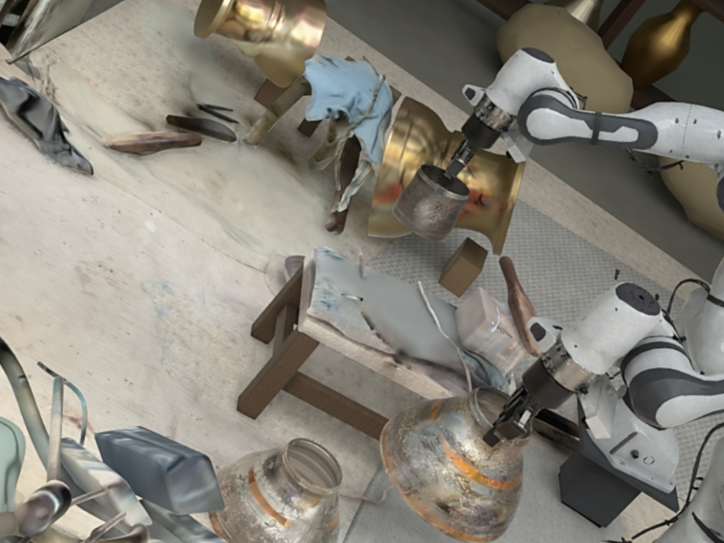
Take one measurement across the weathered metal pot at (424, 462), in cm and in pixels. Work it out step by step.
Real span: about 21.7 cm
Edges: (393, 487), (523, 454)
Span in pixels = sqrt((523 - 393)^2 + (487 - 454)^2) = 134 px
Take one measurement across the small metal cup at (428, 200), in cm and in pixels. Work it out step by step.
Real span: about 12.4 cm
Edges: (406, 186), (457, 218)
Span in pixels = sqrt((457 - 406)^2 + (218 - 186)^2) = 60 px
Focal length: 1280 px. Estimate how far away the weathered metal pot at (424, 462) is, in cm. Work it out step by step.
Depth = focal length * real span / span in pixels = 1280 * 21.7 / 134 = 207.3 cm
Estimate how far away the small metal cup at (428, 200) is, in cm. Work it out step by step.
Depth = focal length * real span / span in pixels = 1280 * 12.4 / 60 = 264.5 cm
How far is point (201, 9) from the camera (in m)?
3.548
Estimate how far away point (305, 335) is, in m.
2.407
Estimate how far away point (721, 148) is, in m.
2.423
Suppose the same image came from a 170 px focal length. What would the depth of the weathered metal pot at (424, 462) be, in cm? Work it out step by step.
Depth = focal length * real span / span in pixels = 170 * 21.7 / 134 = 27.5 cm
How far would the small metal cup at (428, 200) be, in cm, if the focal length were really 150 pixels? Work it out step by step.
Depth = focal length * real span / span in pixels = 150 * 12.4 / 60 = 31.0 cm
